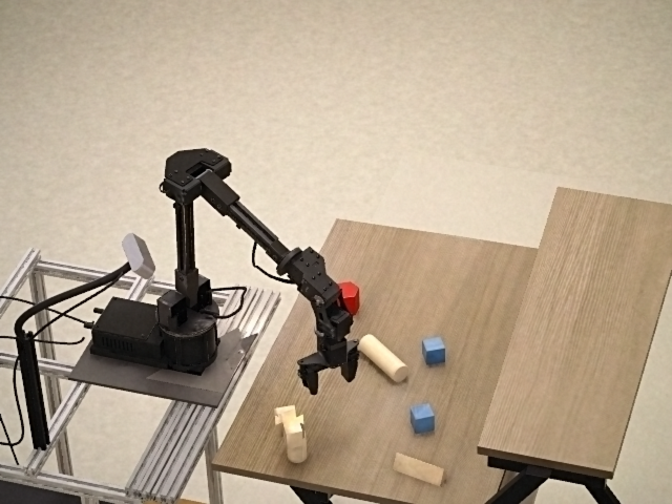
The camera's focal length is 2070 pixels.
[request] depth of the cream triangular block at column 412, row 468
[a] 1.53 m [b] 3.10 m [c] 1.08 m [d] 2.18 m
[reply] b
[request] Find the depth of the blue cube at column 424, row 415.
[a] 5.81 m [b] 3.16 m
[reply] b
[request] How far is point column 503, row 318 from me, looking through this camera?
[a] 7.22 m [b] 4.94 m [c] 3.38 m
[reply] c
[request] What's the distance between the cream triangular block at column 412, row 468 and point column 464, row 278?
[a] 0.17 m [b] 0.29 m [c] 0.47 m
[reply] c
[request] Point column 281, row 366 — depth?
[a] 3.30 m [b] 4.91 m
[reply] a
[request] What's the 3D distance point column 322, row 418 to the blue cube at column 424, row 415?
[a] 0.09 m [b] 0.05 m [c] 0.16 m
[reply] c
